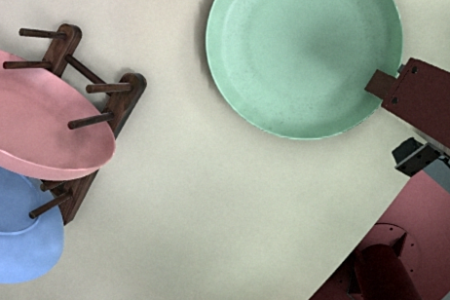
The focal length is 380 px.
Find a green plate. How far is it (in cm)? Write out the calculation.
Location: (266, 30)
Endpoints: (205, 41), (403, 41)
Apparent size = 403 - 205 = 198 px
Physical size ≈ 19.6 cm
Depth = focal length × physical size / apparent size = 380 × 19.6 / 198 = 37.6 cm
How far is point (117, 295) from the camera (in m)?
0.42
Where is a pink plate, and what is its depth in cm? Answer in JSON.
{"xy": [13, 139], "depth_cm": 26.3}
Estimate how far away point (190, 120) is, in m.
0.39
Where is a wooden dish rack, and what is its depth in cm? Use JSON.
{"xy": [55, 61], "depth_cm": 37.3}
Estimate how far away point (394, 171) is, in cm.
39.0
